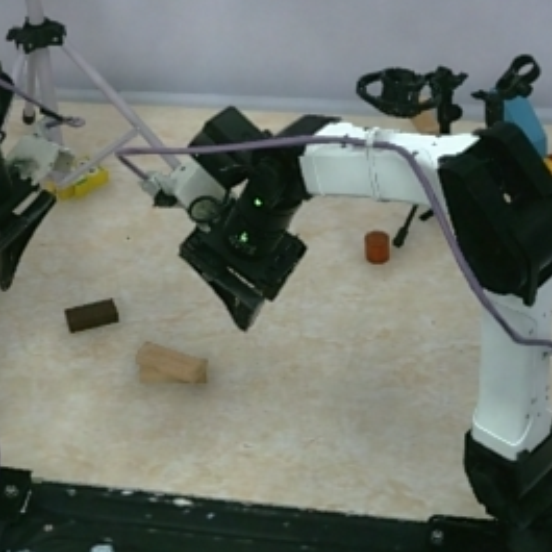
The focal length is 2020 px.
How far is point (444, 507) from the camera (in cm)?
206.4
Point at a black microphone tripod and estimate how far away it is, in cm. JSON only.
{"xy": [394, 78], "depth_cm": 235.3}
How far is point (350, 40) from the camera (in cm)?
264.3
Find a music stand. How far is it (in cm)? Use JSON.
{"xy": [36, 34], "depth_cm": 243.4}
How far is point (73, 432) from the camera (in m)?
2.237
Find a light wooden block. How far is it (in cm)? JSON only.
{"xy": [194, 369], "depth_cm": 224.8}
